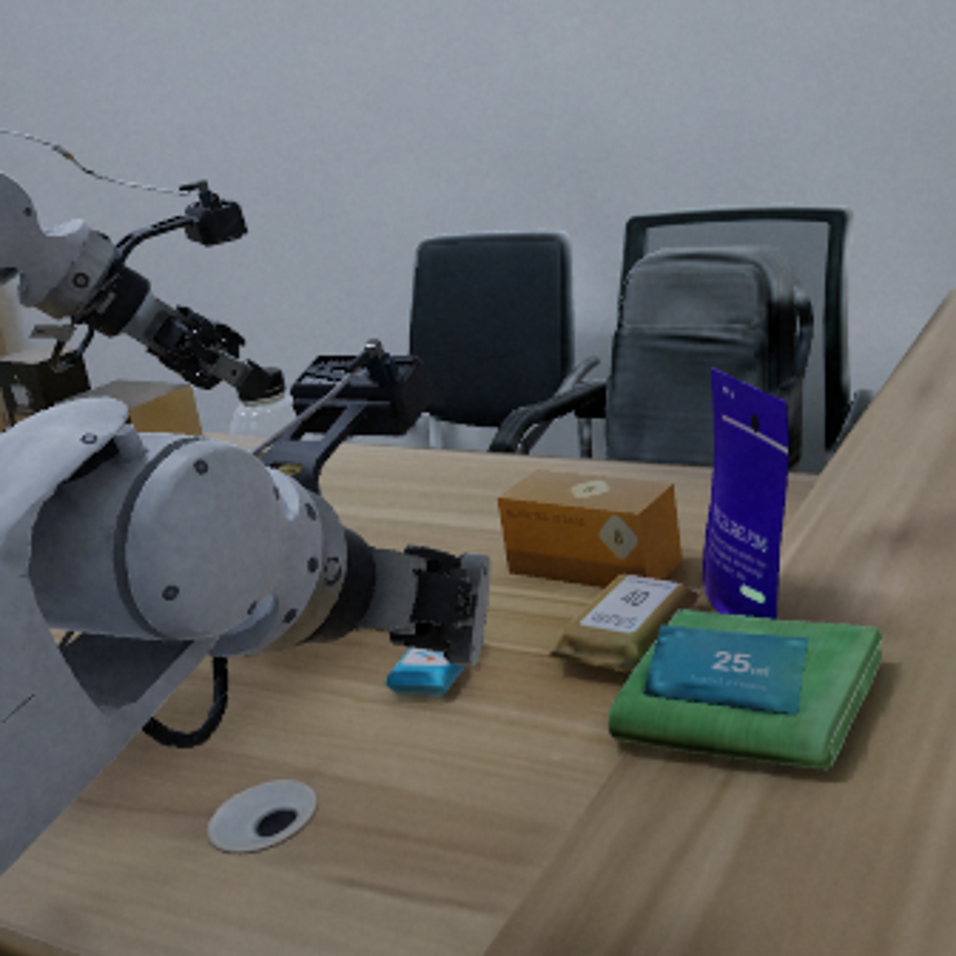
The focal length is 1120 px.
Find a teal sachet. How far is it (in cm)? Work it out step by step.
Position in the image: (687, 652)
Edges: (651, 658), (801, 677)
Apparent span = √((801 - 651)² + (677 - 658)²) = 151 px
Physical span ≈ 11.4 cm
Distance = focal length · physical span / apparent span = 1120 · 11.4 / 151 = 84.6 cm
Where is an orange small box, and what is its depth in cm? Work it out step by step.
Position in the image: (567, 547)
Edges: (501, 521), (679, 539)
Apparent span = √((679 - 501)² + (539 - 521)²) = 179 px
Physical span ≈ 16.8 cm
Distance = focal length · physical span / apparent span = 1120 · 16.8 / 179 = 105.1 cm
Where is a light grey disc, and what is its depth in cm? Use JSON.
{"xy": [234, 826], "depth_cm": 75.3}
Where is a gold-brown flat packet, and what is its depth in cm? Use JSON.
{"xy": [615, 613], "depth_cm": 91.1}
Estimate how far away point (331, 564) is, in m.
0.49
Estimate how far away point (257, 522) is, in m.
0.42
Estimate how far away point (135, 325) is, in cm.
89.8
